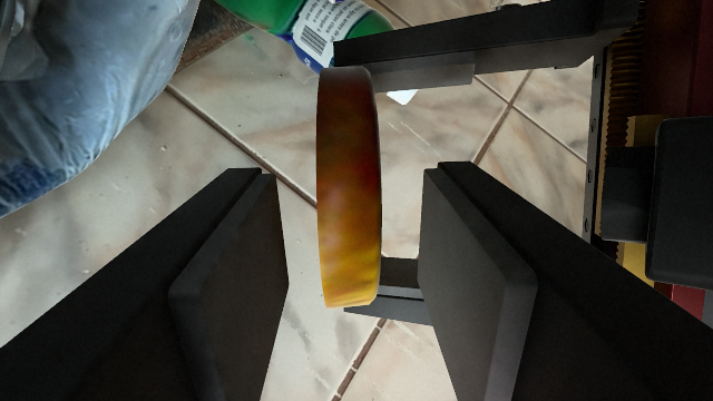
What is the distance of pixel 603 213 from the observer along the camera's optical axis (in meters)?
0.053

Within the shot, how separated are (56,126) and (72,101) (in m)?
0.021

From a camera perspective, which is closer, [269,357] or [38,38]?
[269,357]

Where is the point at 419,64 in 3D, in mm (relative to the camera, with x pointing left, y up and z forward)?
(-16, 35, 84)

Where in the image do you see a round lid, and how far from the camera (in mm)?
(340, 114), 58 mm

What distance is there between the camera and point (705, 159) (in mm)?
42

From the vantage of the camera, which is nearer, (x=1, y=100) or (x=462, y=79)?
(x=462, y=79)

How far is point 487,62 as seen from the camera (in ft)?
0.300

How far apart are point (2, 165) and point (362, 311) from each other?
262mm

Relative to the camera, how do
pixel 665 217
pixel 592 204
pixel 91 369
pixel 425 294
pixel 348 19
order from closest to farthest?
1. pixel 91 369
2. pixel 665 217
3. pixel 425 294
4. pixel 592 204
5. pixel 348 19

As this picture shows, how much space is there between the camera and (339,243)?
0.183ft

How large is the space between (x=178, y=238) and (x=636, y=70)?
0.104 metres

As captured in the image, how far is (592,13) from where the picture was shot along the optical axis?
71 mm

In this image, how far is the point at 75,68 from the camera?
0.223 metres

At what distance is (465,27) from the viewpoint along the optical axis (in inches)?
3.12

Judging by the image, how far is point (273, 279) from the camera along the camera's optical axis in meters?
0.059

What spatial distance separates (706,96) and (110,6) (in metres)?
0.281

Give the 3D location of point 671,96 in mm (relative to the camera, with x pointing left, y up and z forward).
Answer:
(-66, 22, 68)
